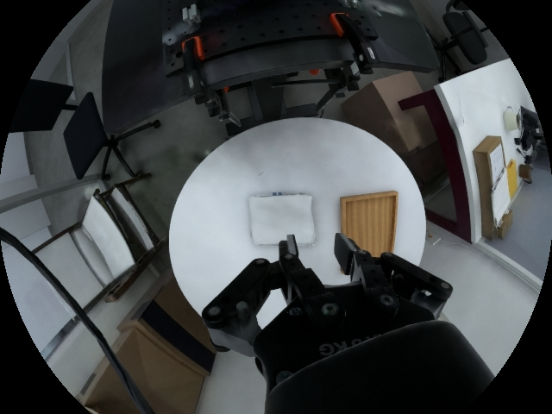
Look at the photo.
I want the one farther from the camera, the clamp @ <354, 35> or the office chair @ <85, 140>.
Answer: office chair
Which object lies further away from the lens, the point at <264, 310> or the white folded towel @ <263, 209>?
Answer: point at <264, 310>
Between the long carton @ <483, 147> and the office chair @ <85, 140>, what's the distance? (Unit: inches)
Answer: 78.0
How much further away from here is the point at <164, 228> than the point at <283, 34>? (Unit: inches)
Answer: 45.4
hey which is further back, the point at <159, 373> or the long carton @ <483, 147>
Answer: point at <159, 373>
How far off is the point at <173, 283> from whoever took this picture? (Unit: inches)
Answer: 40.8
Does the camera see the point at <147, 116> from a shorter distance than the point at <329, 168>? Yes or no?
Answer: Yes
